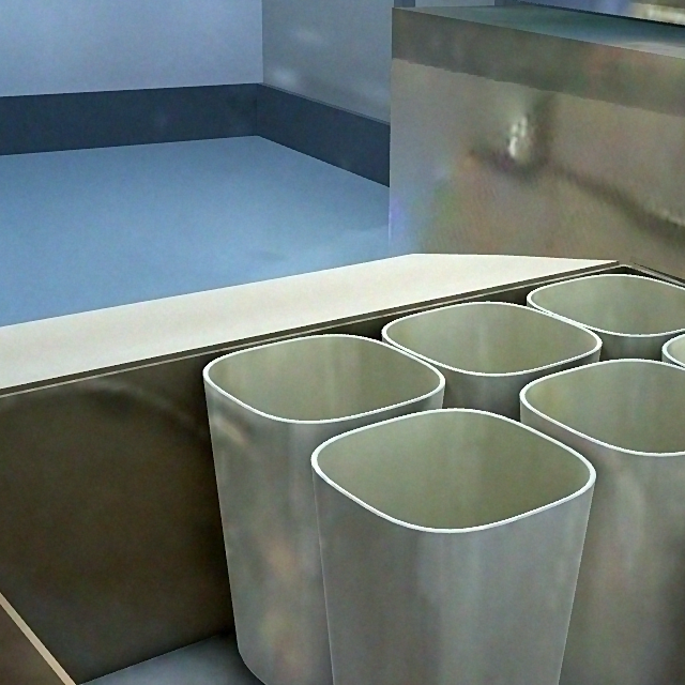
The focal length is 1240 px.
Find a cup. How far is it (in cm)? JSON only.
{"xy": [487, 577], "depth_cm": 48.6}
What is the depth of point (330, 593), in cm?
53.4
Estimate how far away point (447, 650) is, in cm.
49.5
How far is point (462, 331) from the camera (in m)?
0.738
